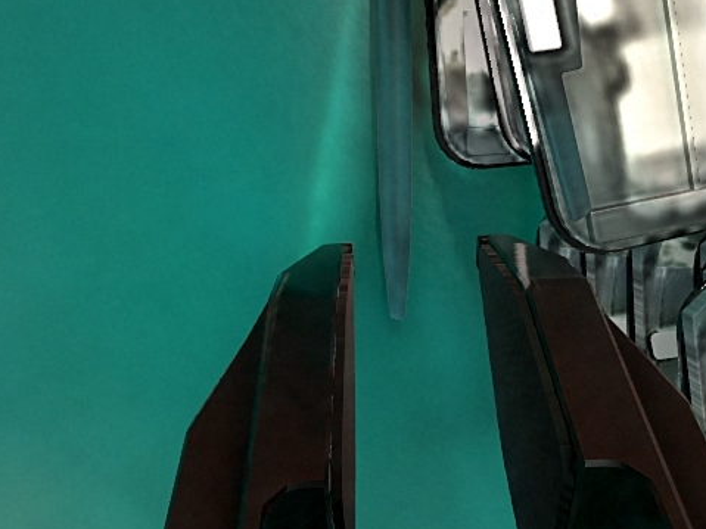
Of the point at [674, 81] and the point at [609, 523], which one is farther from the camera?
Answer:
point at [674, 81]
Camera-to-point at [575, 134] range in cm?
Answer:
10.7
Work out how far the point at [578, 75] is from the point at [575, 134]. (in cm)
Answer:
0.9
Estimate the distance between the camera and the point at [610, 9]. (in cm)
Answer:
10.4
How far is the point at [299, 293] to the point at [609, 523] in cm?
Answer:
3.9
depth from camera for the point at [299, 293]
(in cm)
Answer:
8.1
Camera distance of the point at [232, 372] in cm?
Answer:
8.0
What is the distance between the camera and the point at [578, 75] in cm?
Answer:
10.6
